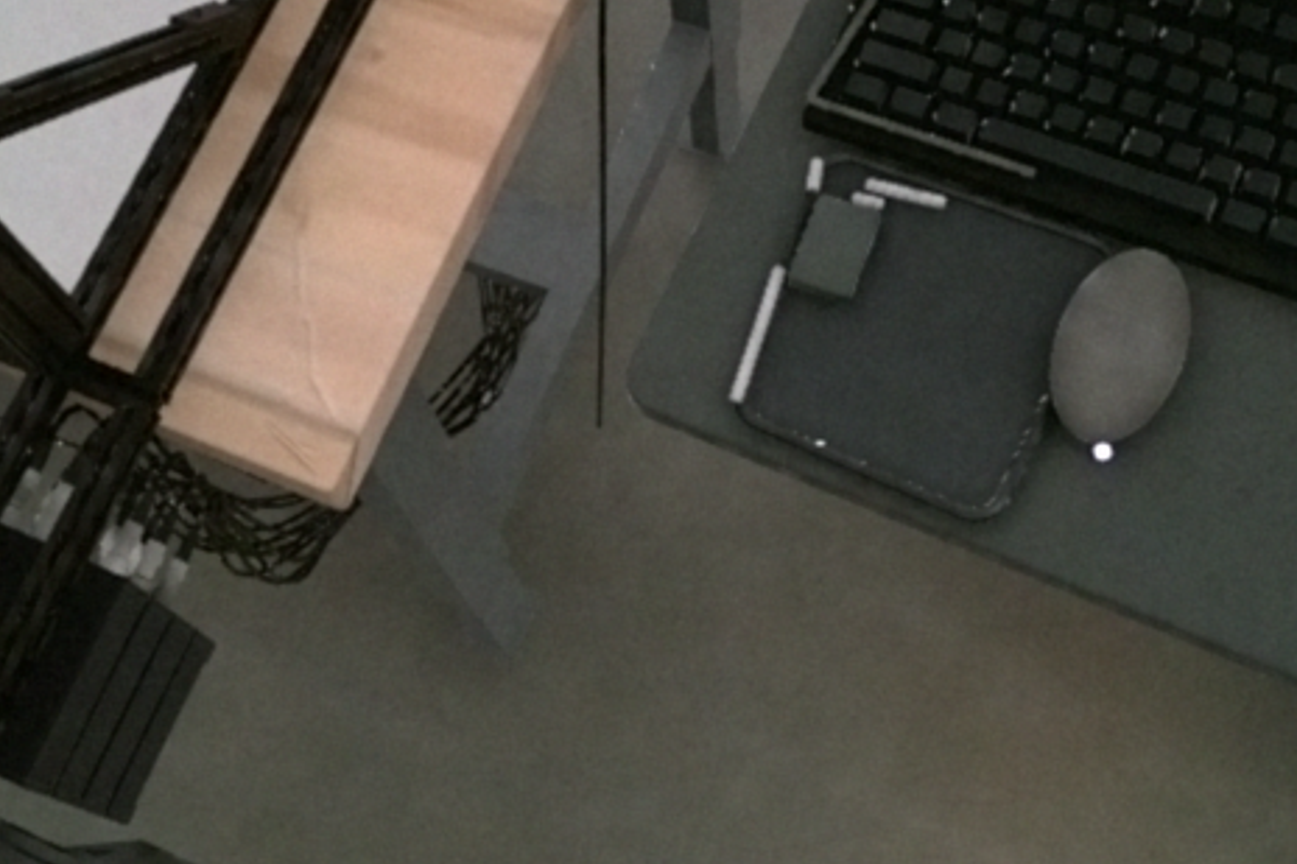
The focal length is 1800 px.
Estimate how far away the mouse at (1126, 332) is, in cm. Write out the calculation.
Physical size ≈ 9.6 cm
Edges: (1076, 434), (1164, 257)
Size in pixels = √((1164 - 1076)² + (434 - 257)²) = 198 px
Depth = focal length × physical size / size in pixels = 1800 × 9.6 / 198 = 87.3 cm
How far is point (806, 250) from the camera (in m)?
0.892
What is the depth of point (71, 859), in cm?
71.6
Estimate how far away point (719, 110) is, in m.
1.860
